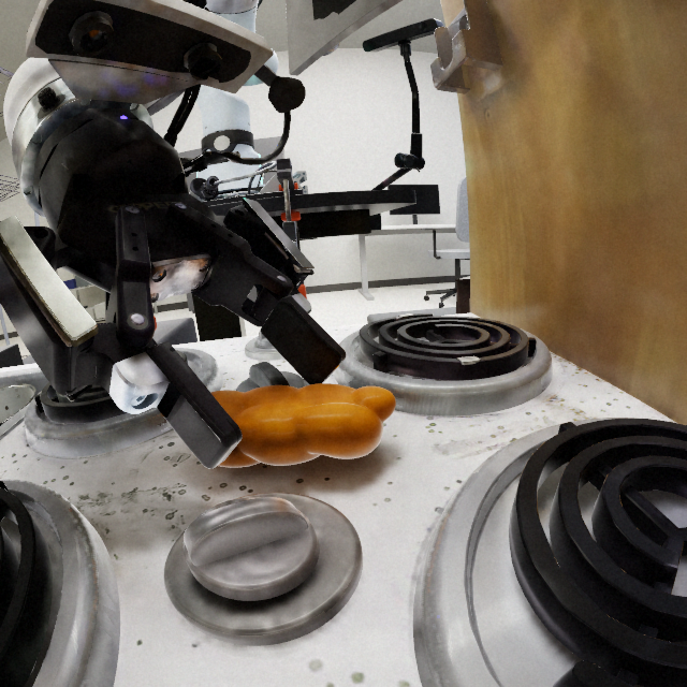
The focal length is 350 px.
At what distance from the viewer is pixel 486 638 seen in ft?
0.160

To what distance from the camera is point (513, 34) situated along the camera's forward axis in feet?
0.513

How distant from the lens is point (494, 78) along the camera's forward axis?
0.198 meters

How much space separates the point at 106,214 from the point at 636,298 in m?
0.241

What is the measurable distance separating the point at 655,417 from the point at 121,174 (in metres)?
0.264

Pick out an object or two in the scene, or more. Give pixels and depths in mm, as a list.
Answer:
- hob knob (274, 532): 74 mm

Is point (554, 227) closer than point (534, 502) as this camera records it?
No

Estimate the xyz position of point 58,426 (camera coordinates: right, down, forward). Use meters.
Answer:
(-0.138, 0.040, 0.126)

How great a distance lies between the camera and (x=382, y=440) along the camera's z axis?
0.133 metres

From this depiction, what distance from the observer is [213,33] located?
4.53 inches

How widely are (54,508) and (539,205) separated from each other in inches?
11.40

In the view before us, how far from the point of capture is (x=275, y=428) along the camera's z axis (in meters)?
0.108

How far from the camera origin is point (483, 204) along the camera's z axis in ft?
0.871

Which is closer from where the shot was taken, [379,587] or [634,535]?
[634,535]

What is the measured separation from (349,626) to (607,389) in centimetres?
16.8

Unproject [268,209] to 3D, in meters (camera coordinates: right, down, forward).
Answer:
(-0.096, -0.172, 0.422)

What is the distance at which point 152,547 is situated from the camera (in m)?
0.080

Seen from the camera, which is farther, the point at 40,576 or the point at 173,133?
the point at 173,133
